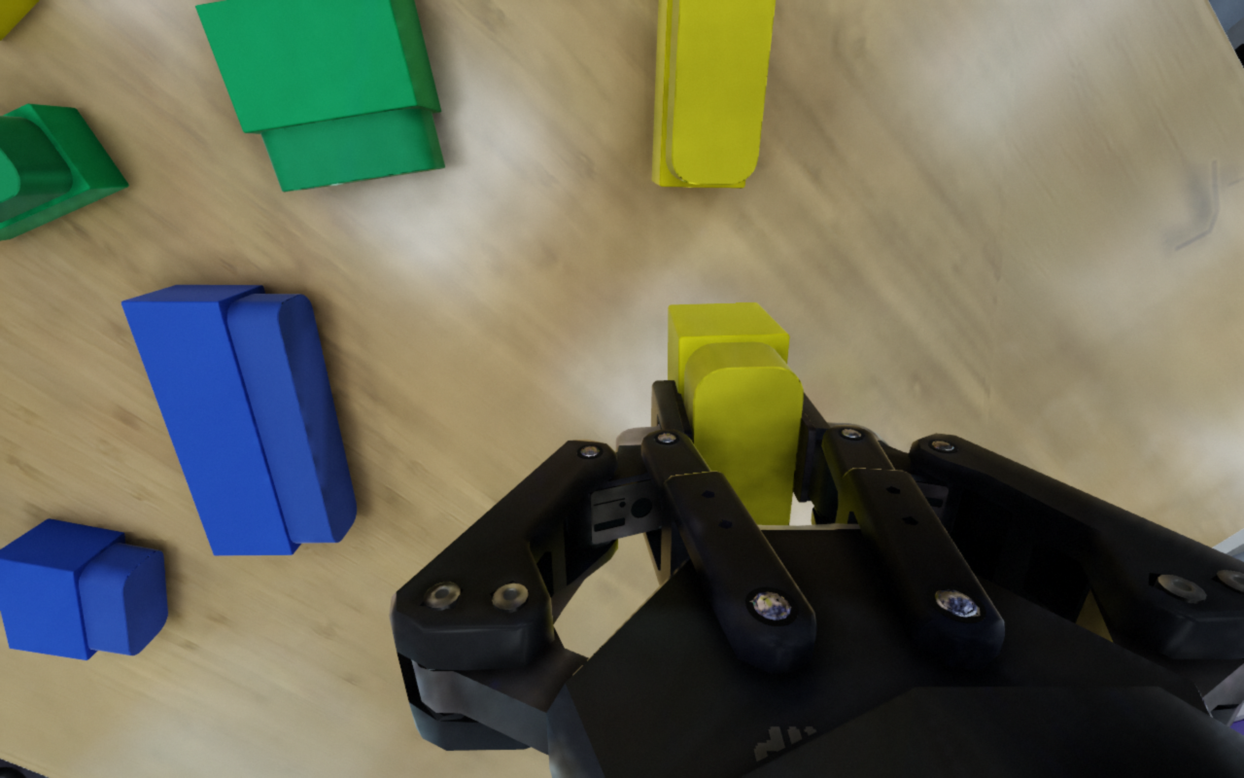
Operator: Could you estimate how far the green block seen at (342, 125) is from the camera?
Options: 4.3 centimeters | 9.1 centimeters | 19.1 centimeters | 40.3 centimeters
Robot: 19.1 centimeters
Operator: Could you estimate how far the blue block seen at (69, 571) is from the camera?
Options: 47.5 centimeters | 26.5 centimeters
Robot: 26.5 centimeters
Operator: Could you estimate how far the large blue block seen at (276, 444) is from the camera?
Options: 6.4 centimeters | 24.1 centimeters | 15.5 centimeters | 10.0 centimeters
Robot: 24.1 centimeters
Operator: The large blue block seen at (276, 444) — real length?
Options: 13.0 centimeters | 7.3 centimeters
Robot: 13.0 centimeters
